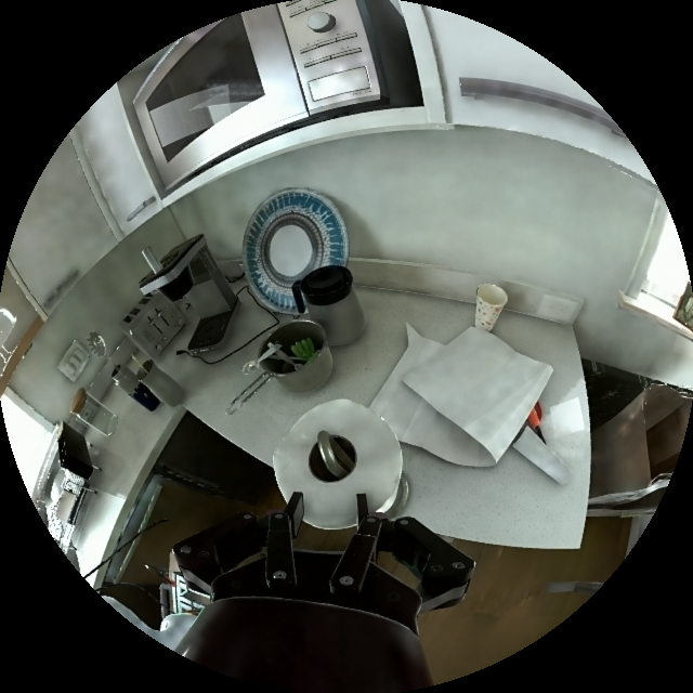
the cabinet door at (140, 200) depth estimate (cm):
38.0
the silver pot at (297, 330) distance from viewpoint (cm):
63.3
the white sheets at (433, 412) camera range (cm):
46.9
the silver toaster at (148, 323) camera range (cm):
74.9
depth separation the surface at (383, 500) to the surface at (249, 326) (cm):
65.2
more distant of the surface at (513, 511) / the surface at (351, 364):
surface at (351, 364)
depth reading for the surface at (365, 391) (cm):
55.6
